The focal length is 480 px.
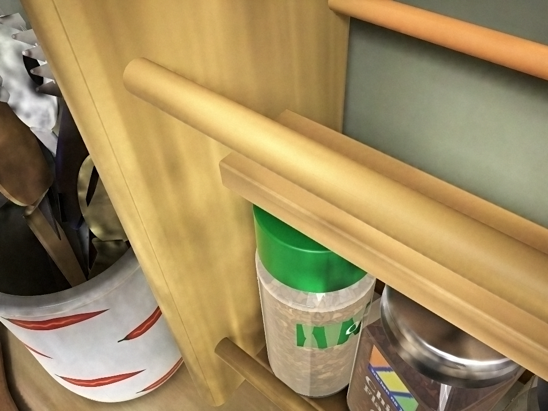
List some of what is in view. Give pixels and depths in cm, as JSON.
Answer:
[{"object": "dark grey utensil", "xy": [48, 210], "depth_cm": 37.0}]

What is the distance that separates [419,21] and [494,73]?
0.031m

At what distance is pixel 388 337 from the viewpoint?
5.53 inches

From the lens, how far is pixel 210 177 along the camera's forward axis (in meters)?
0.137

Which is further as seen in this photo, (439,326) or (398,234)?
(439,326)

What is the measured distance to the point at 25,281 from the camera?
15.68 inches

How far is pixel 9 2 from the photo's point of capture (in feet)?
1.171

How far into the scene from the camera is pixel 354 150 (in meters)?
0.137

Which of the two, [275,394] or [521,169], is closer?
[521,169]

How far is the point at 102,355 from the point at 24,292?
100 mm

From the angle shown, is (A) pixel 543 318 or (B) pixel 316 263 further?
(B) pixel 316 263

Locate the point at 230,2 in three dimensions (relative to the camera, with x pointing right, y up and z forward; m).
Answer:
(-0.010, 0.048, 0.112)

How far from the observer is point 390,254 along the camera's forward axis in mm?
112

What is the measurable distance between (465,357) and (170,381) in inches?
14.34

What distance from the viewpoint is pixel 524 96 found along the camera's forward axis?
0.458 ft

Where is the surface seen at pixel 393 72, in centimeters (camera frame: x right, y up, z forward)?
(4.1, 4.6, 16.5)

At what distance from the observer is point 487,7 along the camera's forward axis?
13.1 centimetres

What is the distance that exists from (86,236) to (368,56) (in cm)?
29.6
